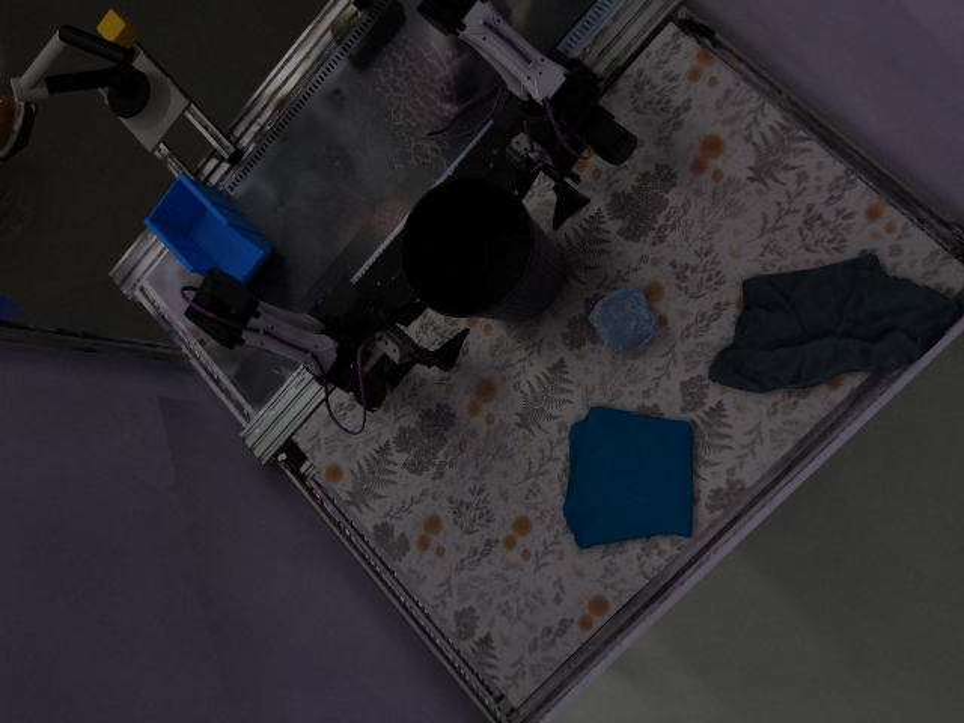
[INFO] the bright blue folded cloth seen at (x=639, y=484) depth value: 1.65 m
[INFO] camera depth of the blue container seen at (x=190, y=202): 1.98 m
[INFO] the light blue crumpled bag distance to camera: 1.63 m
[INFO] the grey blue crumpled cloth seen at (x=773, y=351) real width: 0.18 m
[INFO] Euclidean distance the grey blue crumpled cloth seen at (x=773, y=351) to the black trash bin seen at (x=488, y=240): 0.57 m
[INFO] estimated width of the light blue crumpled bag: 0.10 m
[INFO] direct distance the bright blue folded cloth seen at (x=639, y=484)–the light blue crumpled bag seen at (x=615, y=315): 0.30 m
